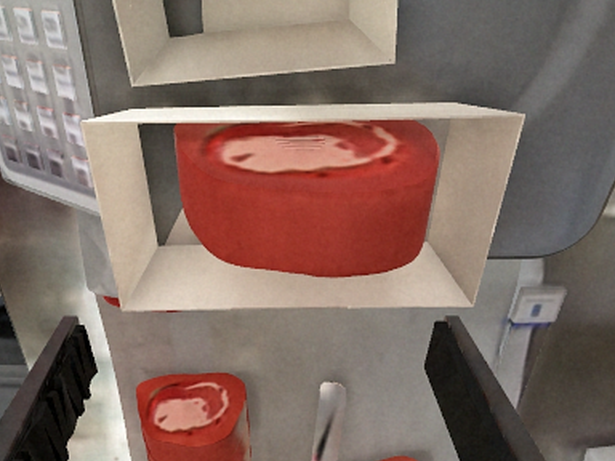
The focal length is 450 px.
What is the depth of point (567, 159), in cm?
19.8
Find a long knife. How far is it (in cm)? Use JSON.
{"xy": [329, 431], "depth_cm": 43.4}
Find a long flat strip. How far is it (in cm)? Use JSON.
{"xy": [510, 365], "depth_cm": 40.2}
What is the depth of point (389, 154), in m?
0.143
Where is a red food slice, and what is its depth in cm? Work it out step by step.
Position in the image: (188, 423)
Endpoints: (140, 420), (246, 420)
Size in the image = 246 − 140 = 106 px
Physical size ≈ 8.6 cm
Depth = focal length × physical size ÷ size in the image = 450 × 8.6 ÷ 106 = 36.5 cm
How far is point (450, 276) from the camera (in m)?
0.196
